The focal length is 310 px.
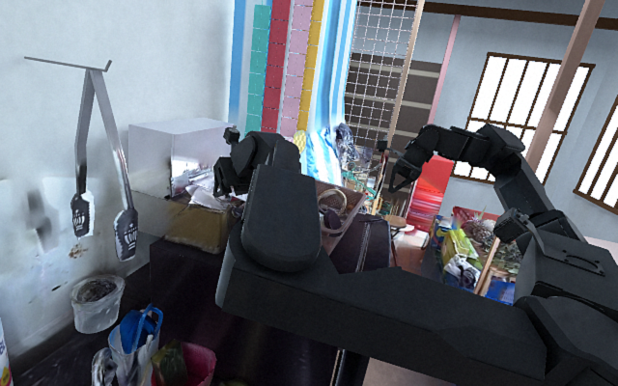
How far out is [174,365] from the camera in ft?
2.194

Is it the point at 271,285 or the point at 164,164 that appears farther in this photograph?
the point at 164,164

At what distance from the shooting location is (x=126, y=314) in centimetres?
65.5

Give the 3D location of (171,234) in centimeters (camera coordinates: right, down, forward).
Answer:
(-31.5, 9.4, 70.0)

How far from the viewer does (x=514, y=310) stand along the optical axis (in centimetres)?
34.2

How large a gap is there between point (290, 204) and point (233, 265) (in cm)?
9.4

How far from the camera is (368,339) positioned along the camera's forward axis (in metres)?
0.297

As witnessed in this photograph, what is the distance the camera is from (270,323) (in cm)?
30.3

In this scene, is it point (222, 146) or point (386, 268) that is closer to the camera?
point (386, 268)

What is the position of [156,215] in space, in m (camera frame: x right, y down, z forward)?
(-0.346, 0.052, 0.697)

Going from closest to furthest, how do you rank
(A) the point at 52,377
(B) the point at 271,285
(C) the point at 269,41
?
(B) the point at 271,285, (A) the point at 52,377, (C) the point at 269,41

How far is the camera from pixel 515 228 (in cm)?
48.8

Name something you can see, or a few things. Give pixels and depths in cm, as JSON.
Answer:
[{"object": "fridge", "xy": [377, 230], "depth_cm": 95.1}, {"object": "cup", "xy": [95, 314], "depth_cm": 60.2}]

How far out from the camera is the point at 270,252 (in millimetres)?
270

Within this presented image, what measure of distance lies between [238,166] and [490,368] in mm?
477

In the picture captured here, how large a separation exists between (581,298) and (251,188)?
43.8 cm

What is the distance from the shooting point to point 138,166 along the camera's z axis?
67.7 cm

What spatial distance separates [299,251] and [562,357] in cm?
27.3
